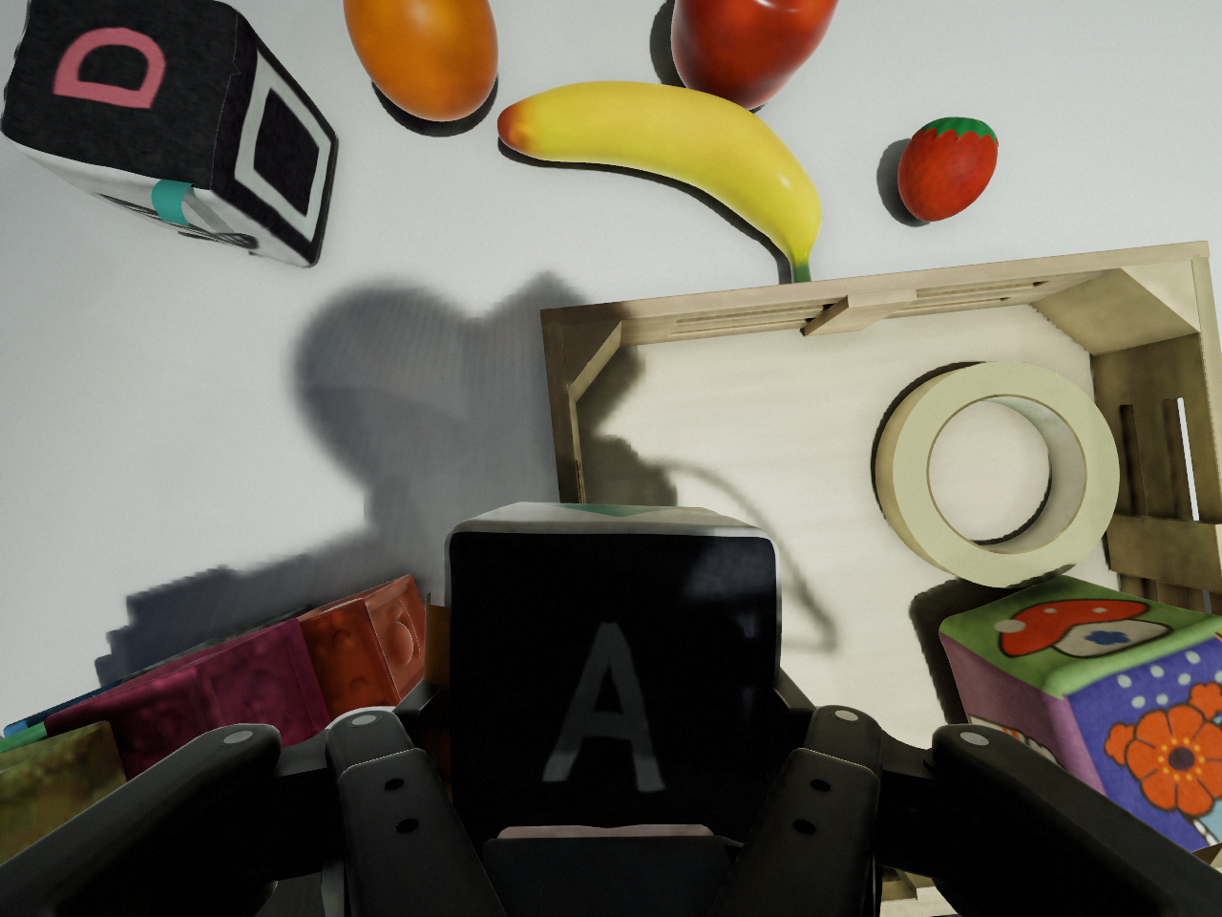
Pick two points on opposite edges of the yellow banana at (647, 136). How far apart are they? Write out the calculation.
Real size: about 14.6 cm
Edges: (547, 89), (821, 220)
Size in the image = sqrt((821 - 547)^2 + (220 - 89)^2) = 304 px
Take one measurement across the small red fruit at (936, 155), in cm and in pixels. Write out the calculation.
Real size: about 4.5 cm
Edges: (914, 133), (978, 197)
Size in the image = sqrt((978 - 914)^2 + (197 - 133)^2) = 91 px
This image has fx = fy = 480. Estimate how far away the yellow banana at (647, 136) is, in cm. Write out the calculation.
Depth = focal length * real size / size in the image = 480 * 14.6 / 304 = 23.1 cm
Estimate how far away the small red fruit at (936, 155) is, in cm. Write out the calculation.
Depth = focal length * real size / size in the image = 480 * 4.5 / 91 = 23.7 cm
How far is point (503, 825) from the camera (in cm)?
10.6
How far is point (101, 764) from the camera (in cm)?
14.8
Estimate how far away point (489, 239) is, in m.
0.266
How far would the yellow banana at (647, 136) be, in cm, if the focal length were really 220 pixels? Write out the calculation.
Depth = focal length * real size / size in the image = 220 * 14.6 / 304 = 10.6 cm
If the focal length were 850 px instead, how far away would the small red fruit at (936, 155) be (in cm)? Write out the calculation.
Depth = focal length * real size / size in the image = 850 * 4.5 / 91 = 42.0 cm
